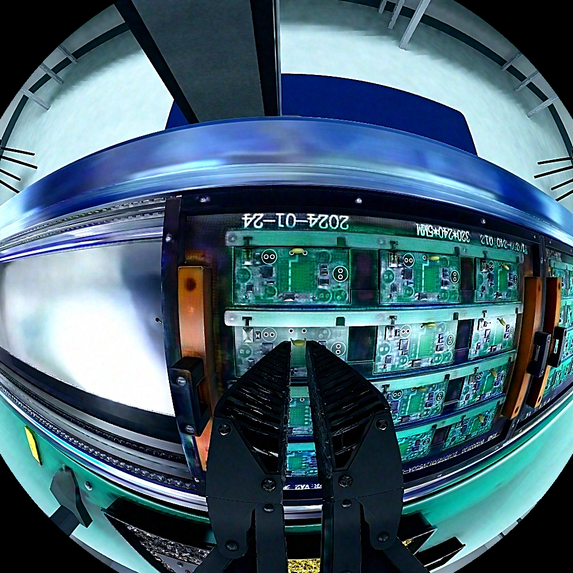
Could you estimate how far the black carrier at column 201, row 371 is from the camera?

Approx. 10.8 cm.

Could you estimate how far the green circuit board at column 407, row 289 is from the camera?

Approx. 12.8 cm.

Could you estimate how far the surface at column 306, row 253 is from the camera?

Approx. 12.7 cm.

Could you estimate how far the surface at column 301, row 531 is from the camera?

Approx. 13.1 cm.

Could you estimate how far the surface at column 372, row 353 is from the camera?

Approx. 13.2 cm.

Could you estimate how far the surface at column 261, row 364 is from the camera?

Approx. 9.5 cm.

